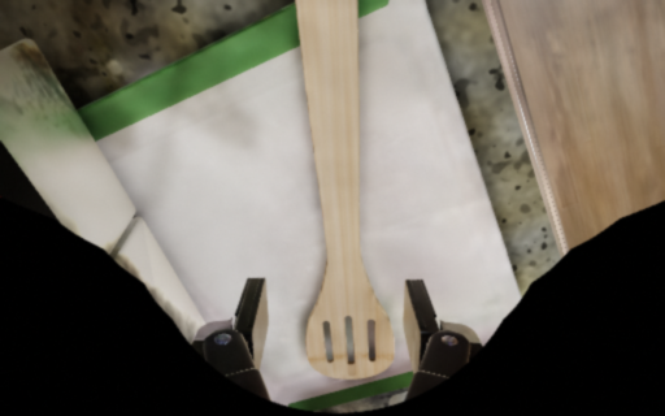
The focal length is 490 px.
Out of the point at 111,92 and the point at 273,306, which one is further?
the point at 273,306

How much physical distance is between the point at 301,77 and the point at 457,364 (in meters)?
0.153

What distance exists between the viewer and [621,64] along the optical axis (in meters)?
1.090

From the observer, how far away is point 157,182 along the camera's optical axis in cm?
26.8

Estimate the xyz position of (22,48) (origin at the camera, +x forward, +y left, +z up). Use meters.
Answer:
(0.211, 0.133, 0.069)

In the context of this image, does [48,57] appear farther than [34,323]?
Yes

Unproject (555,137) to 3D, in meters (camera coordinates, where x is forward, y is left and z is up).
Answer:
(1.192, -0.541, 0.172)

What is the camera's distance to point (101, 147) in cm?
25.6

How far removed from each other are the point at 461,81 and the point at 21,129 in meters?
0.198

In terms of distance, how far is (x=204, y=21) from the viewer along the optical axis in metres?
0.228

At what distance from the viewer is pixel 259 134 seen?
0.251 m

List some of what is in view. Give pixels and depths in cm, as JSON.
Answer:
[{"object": "wooden utensil", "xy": [333, 47], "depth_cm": 21.9}]

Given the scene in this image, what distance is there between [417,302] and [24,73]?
7.41 inches

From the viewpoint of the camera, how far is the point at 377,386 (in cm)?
36.5

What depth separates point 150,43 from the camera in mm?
234

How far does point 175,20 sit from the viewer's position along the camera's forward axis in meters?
0.228

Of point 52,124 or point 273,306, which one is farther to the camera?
point 273,306

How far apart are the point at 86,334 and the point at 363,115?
23.4cm
